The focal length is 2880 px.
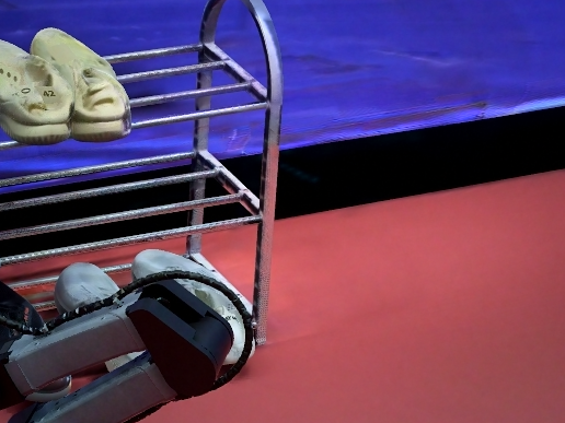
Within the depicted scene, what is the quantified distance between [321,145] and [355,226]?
0.13 m

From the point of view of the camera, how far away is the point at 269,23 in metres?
3.73

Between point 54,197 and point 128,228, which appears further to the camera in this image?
point 128,228

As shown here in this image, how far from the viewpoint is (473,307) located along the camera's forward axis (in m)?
4.03

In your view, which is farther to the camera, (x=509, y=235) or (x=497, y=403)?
(x=509, y=235)

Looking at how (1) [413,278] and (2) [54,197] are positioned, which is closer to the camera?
(2) [54,197]

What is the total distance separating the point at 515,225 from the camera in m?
4.27

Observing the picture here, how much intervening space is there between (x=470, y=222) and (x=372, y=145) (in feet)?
0.60

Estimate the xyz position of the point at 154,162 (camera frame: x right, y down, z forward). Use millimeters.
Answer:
(-175, -67, 3944)

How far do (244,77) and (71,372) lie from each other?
641 mm

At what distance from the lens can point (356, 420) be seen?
373.8cm

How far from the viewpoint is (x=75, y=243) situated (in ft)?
13.41

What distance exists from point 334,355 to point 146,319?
0.70 metres

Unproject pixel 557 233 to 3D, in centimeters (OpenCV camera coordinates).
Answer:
(40.7, 3.2, 425.7)

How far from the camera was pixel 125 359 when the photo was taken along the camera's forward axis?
3718 millimetres

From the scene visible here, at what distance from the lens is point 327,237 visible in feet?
13.76

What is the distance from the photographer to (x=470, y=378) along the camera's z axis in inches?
151.75
